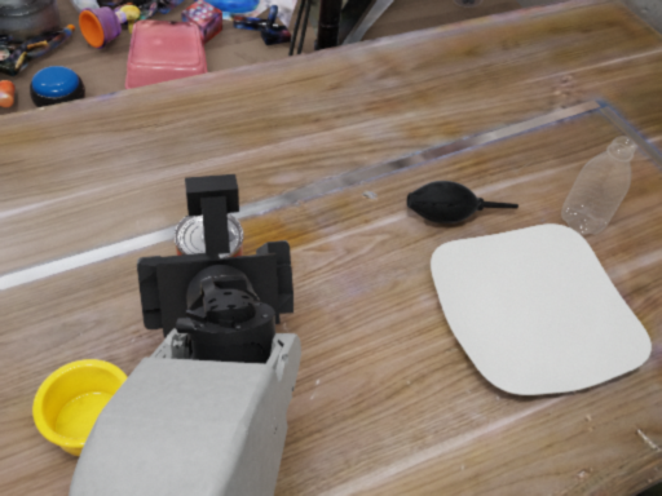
Report the depth difference of the purple cup at x=93, y=30 with respect to the black air blower at x=438, y=208. Answer in mm. Tell me briefly. by 425 mm
At what distance from the camera does the white plate at x=529, y=331 appear (mm)? Answer in a sentence. It's roughly 781 mm from the lens.
How much is the distance from the purple cup at x=93, y=30 to the surface at x=260, y=389 (mm)? Tell me briefly. Best guess: 1040 mm.
What's the z-distance of the surface at x=450, y=35 from the camera (mm)? Tell me briefly. 1141 mm.
The surface at x=10, y=70 or the surface at x=260, y=389, which one's closer? Answer in a sentence. The surface at x=260, y=389 is in front.
The surface at x=410, y=212 is how far from the camera (mm)? Tell me briefly. Depth: 885 mm.
Camera-to-surface at x=335, y=410 range (mm)? Tell me briefly. 704 mm or so.
